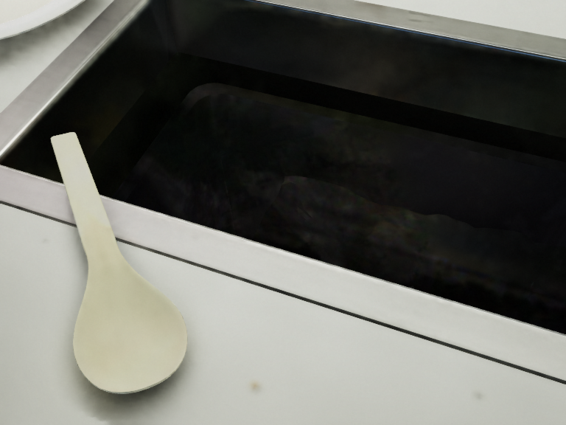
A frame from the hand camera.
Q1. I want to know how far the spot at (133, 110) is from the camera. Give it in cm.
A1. It's roughly 63.2 cm from the lens.

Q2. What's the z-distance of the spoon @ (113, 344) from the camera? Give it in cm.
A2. Approximately 20.7 cm.

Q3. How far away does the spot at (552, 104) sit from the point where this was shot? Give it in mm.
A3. That's 318 mm.

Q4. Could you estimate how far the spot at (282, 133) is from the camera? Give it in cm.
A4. About 70.1 cm from the camera.

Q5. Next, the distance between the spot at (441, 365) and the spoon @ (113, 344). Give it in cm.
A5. Straight line: 10.9 cm.

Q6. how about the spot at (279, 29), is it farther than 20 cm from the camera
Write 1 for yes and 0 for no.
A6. 1

